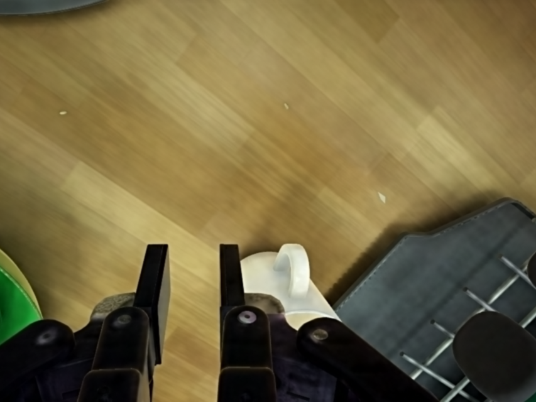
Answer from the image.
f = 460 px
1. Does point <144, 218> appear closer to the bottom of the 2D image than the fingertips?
No.
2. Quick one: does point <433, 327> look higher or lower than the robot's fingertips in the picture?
Point <433, 327> is lower in the picture.
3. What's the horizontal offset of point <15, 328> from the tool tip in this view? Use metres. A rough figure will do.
0.13 m left, approximately.
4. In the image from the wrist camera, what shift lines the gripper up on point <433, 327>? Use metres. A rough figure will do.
Correction is 0.18 m right and 0.15 m down.
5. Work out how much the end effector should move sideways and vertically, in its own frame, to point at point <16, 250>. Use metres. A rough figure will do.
You'd move 0.13 m left and 0.07 m down.
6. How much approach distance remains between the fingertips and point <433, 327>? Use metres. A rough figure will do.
0.14 m in the pointing direction.
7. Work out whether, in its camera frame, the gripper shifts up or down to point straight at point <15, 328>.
Down from the camera's view.
